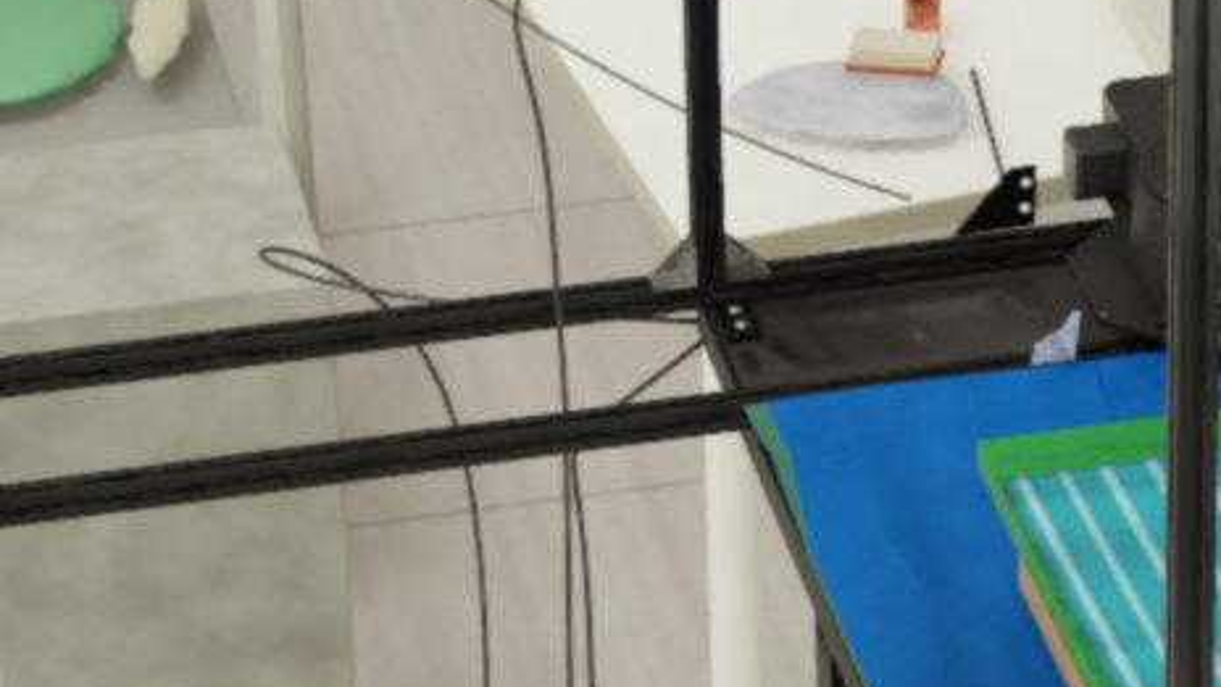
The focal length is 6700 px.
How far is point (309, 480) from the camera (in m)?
4.169
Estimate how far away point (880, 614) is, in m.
4.041
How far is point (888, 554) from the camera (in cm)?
410.1
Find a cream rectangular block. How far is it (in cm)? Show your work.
Location: (922, 53)
Edge pixels: (847, 48), (944, 55)
Size in the image = sqrt((944 - 847)^2 + (55 - 48)^2) = 97 px
Actual size ≈ 6.8 cm
Distance from the camera = focal length * actual size / size in the image = 6700 * 6.8 / 97 = 469.7 cm
